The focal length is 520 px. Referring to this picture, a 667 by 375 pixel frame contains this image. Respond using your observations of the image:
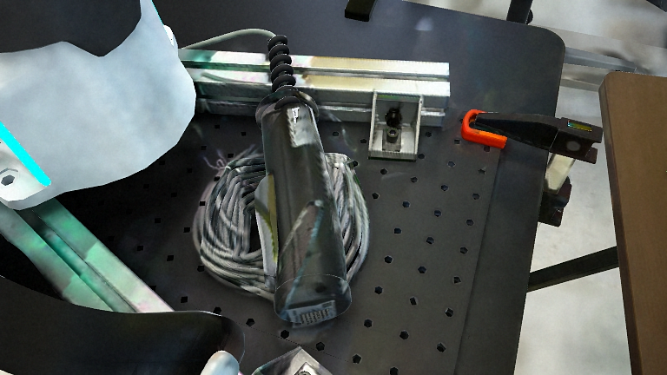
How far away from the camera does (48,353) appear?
21.7cm

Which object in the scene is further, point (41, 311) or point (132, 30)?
point (132, 30)

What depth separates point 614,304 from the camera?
1126mm

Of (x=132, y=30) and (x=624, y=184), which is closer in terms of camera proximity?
(x=132, y=30)

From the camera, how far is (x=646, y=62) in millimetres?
1567

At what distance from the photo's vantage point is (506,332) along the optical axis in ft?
1.181

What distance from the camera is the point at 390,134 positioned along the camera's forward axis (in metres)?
0.421

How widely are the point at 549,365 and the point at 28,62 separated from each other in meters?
1.068

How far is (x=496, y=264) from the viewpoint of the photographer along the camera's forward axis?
1.279 ft

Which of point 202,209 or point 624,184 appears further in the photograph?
point 624,184

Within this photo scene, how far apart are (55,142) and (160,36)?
9.9cm

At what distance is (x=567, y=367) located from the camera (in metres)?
1.051

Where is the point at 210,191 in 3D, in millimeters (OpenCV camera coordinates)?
(-98, 3, 415)

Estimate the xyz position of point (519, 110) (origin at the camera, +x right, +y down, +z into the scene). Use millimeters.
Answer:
(171, -71, 479)

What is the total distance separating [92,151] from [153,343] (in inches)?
6.43

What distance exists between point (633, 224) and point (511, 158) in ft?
0.354

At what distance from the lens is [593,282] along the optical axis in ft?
3.796

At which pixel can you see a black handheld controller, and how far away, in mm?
[308, 274], 319 mm
